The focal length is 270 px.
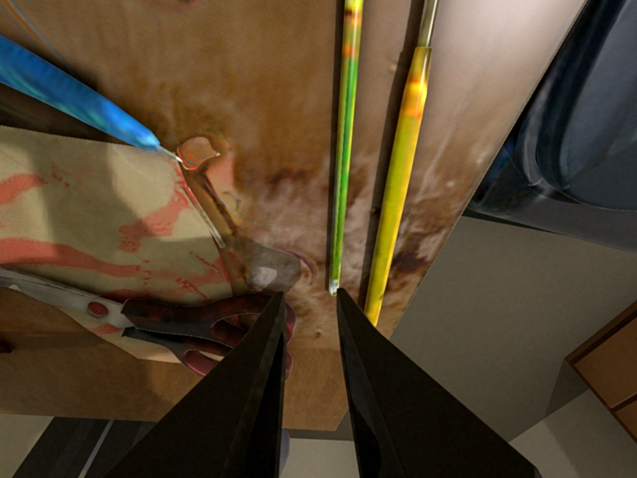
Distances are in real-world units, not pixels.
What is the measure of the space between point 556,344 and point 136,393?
198.3cm

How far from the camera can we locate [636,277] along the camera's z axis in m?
1.204

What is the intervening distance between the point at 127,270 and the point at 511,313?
1.613 m

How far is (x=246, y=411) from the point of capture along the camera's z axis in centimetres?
5.3

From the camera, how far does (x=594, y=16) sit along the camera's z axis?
0.154 meters

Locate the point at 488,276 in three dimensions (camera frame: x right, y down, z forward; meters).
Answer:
(0.735, 0.161, 1.167)

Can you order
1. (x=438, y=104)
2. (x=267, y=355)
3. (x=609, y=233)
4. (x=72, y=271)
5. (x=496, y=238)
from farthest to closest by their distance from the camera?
(x=496, y=238), (x=609, y=233), (x=72, y=271), (x=438, y=104), (x=267, y=355)

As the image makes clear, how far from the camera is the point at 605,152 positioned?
18.7 centimetres

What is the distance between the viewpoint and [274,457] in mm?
80

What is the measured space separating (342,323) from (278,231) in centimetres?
5.4

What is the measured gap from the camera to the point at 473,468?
0.127 ft

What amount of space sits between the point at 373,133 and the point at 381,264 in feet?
0.191

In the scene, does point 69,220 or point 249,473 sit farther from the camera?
point 69,220

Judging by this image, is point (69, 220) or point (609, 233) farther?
point (609, 233)

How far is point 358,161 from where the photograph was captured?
0.108 m

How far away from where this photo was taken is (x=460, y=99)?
96mm

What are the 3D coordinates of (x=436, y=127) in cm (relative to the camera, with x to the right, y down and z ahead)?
(4.5, -4.2, 10.2)

